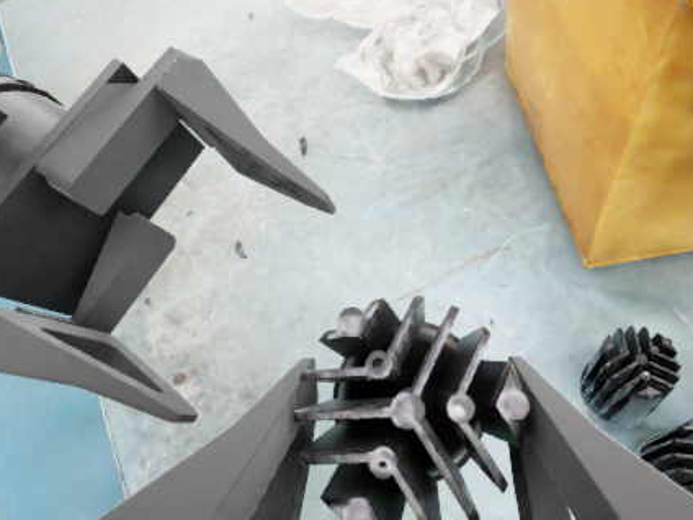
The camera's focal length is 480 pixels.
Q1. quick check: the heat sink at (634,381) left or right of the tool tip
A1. Right.

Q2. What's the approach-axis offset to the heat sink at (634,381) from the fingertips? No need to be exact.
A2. Around 13cm.

